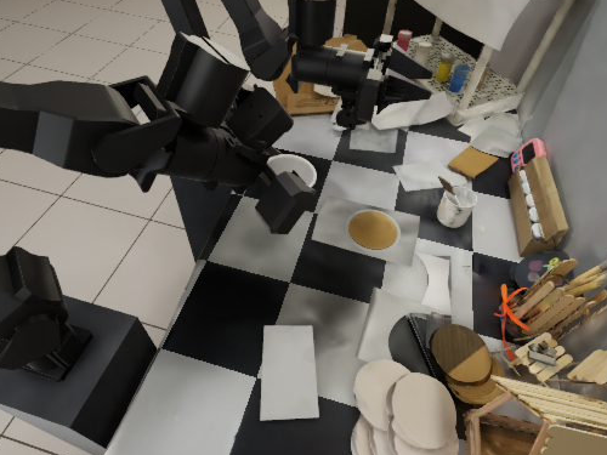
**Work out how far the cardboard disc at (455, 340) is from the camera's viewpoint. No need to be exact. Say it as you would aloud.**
forty-nine centimetres

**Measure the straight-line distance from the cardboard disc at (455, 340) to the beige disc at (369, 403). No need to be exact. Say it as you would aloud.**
fourteen centimetres

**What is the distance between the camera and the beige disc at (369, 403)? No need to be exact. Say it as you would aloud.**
forty-four centimetres

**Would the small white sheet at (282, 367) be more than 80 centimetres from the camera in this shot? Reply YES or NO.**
NO

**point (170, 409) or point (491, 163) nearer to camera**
point (170, 409)

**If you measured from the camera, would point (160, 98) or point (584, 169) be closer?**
point (160, 98)

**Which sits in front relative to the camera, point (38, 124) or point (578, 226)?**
point (38, 124)

